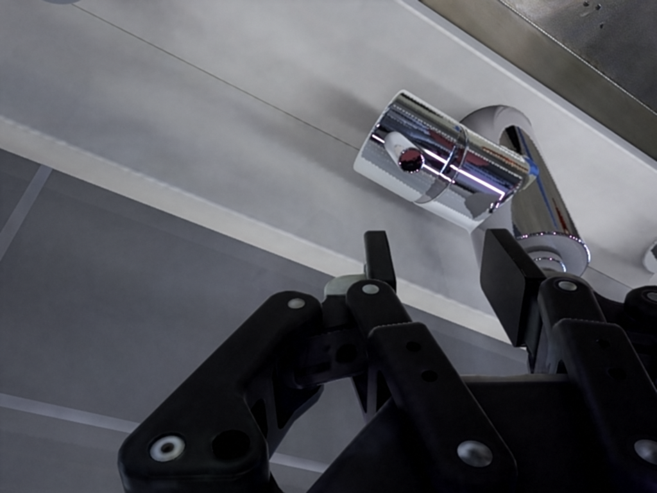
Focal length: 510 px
To line up with the spot at pixel (516, 366), the gripper must shift right.
Looking through the camera, the spot at pixel (54, 266) is about 19 cm away.
The photo places the spot at pixel (516, 366) at a depth of 31 cm.
In the pointing direction, the distance still to close between the jaws and the spot at pixel (656, 123) is 32 cm.
The horizontal and vertical correction to target the spot at pixel (54, 266) is 14 cm to the left and 1 cm down.
To grasp the spot at pixel (656, 123), the jaws have to slide right.
